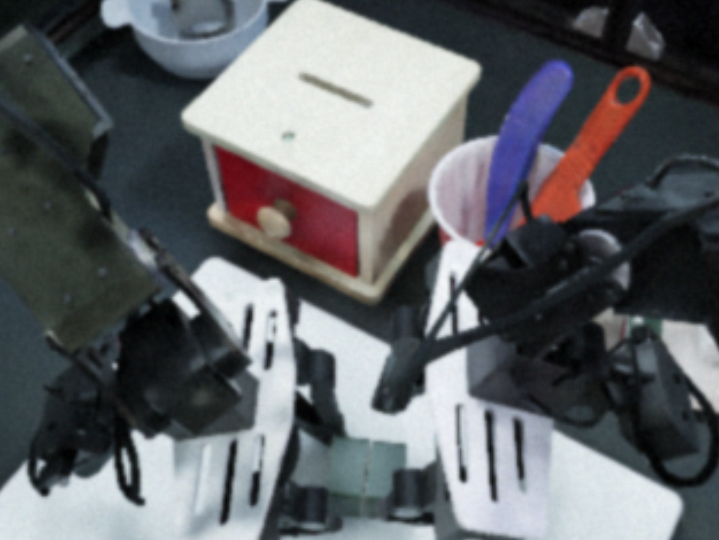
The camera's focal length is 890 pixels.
Input: Camera-to-spot at pixel (290, 35) range? Use centimetres. A rough figure will do. Format: JSON
Output: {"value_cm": 62}
Input: Could you tell me how far apart the orange-red utensil at (582, 155) and the wooden box at (350, 127) really are? Use centimetres. A rough figure will do. Format: JSON
Output: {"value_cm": 15}
Input: What's the distance to the orange-red utensil at (582, 155) from the camera position? Use centimetres. A rough figure will do. Format: JSON
Output: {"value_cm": 53}
Input: From where the camera stands, is the wooden box at (350, 127) or the spot at pixel (205, 350) closer? Format: JSON
Output: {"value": "spot at pixel (205, 350)"}
Input: Along the viewing direction, how far away is the spot at pixel (520, 297)? Use centimetres. A rough figure will do. Format: JSON
Output: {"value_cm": 34}
